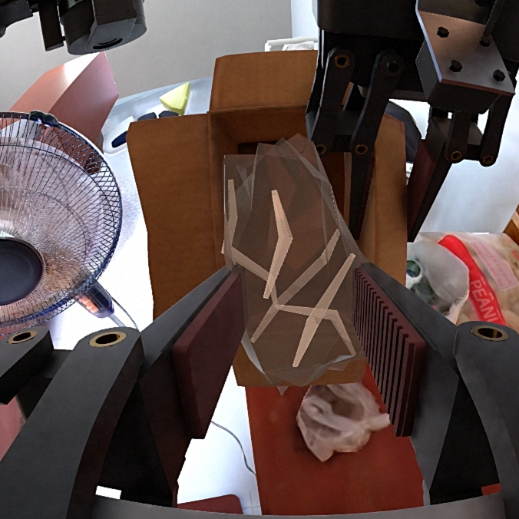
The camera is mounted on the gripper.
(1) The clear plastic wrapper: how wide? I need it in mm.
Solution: 43
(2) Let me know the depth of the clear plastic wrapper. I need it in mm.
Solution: 107
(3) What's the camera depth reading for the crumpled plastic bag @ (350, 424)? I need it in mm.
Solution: 272
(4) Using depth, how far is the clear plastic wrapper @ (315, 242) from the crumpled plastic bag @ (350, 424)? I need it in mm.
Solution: 206
